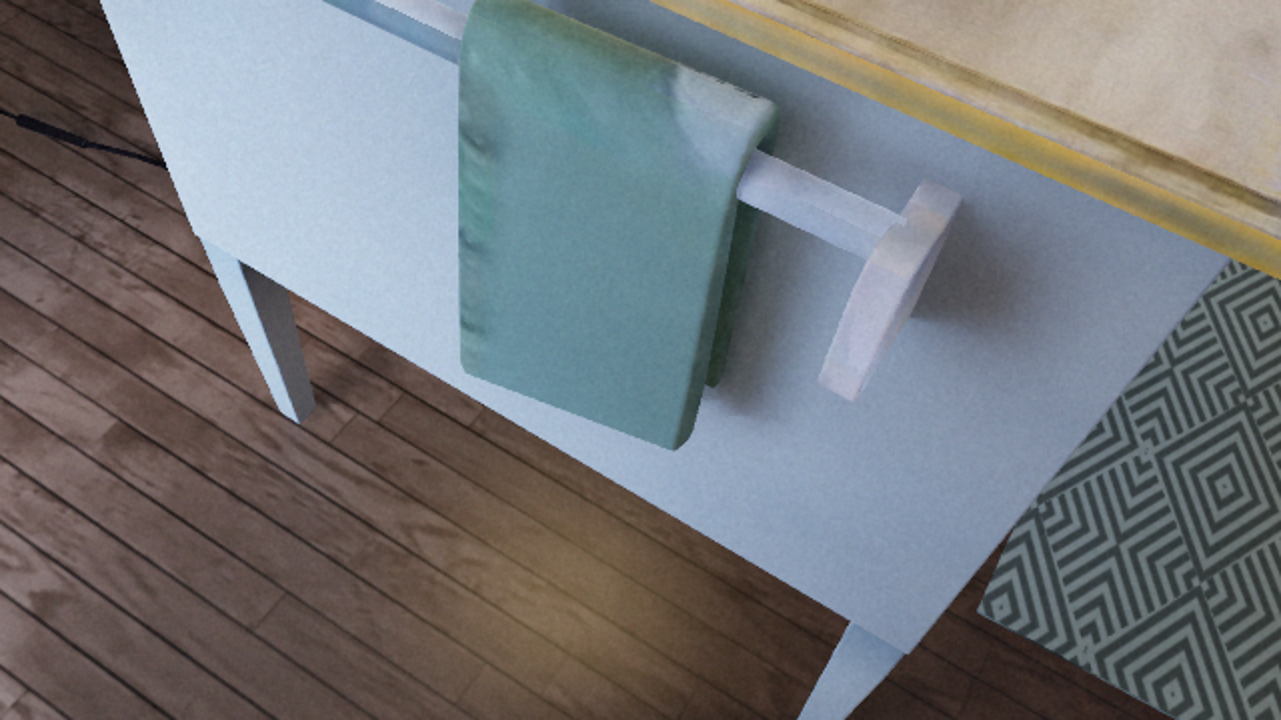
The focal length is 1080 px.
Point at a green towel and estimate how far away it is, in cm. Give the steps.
Location: (583, 249)
Endpoints: (458, 193), (748, 259)
Apparent size = √((748 − 458)² + (259 − 193)²) = 297 px
Actual size ≈ 16.1 cm
Depth = focal length × actual size / apparent size = 1080 × 16.1 / 297 = 58.5 cm
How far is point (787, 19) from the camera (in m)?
0.455
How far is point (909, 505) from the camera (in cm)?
69.5
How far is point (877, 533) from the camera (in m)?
0.739
